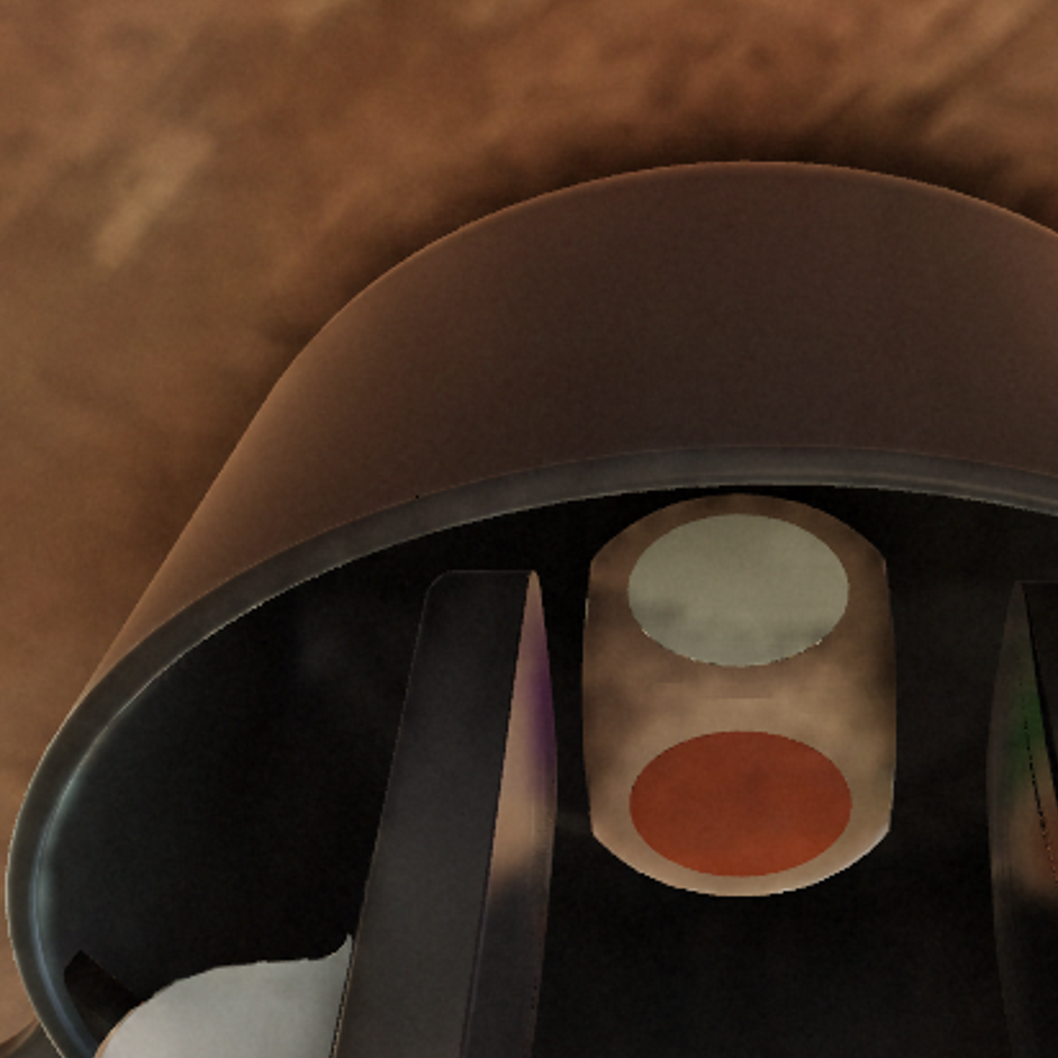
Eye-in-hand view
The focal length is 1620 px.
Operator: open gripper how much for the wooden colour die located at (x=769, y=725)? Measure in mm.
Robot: 21 millimetres
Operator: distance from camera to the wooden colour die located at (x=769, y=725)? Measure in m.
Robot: 0.104 metres
